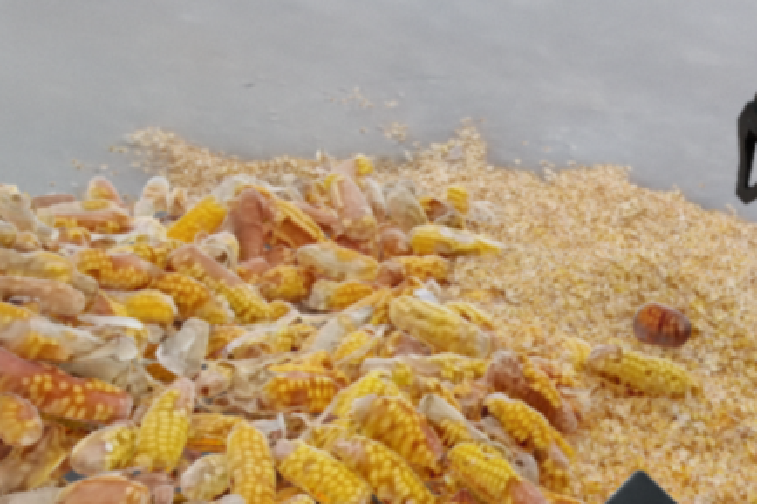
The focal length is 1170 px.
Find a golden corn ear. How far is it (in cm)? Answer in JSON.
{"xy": [525, 422], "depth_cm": 89.6}
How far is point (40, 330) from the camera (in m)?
0.843
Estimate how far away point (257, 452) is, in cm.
82.6
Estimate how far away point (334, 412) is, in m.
0.874
